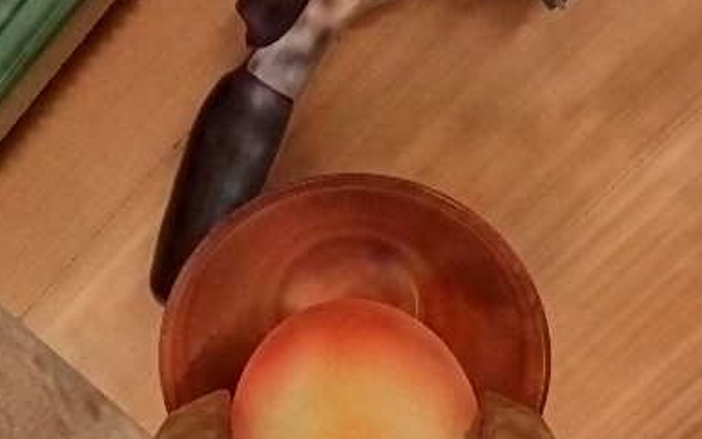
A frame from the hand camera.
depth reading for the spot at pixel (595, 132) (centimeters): 26.6
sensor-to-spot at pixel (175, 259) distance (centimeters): 24.8
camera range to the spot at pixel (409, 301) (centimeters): 27.7
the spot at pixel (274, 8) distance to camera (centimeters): 21.7
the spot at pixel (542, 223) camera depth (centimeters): 27.5
